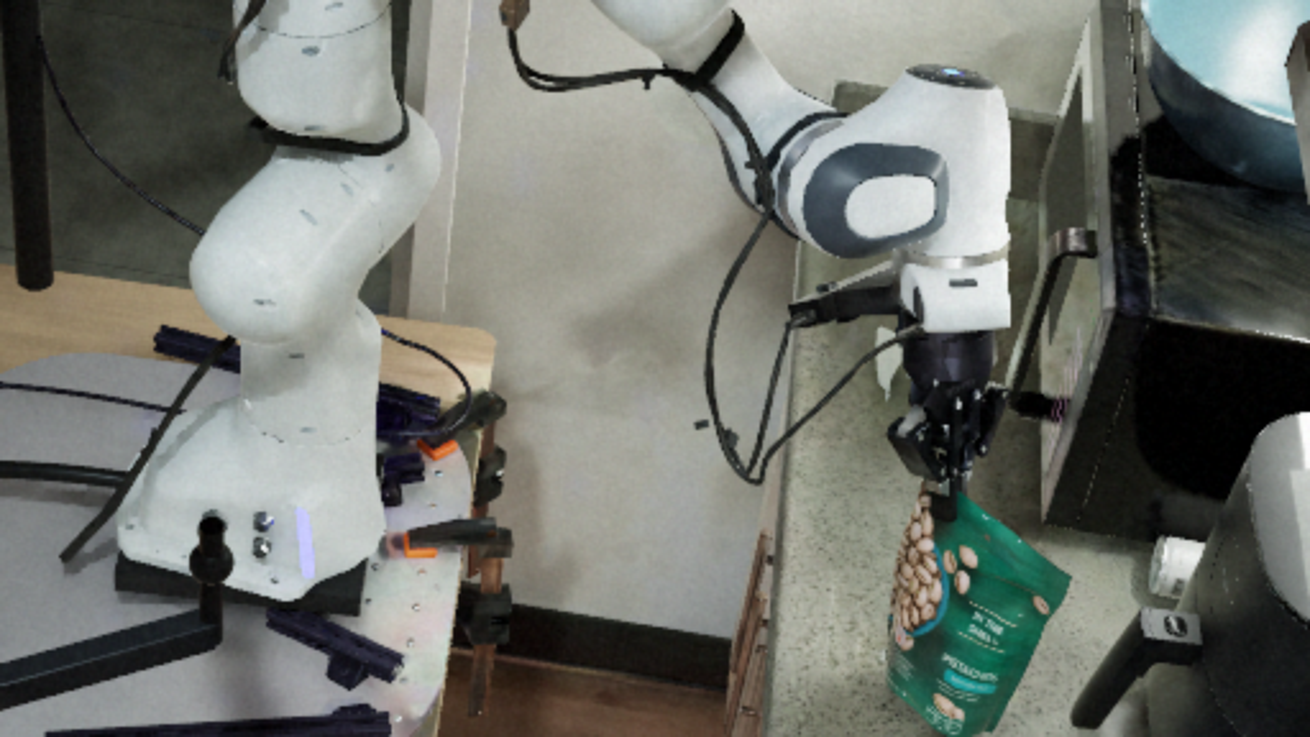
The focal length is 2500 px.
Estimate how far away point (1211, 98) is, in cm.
207.2
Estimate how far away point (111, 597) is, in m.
2.08
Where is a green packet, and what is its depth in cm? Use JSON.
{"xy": [947, 641], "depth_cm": 198.7}
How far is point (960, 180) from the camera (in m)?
1.82
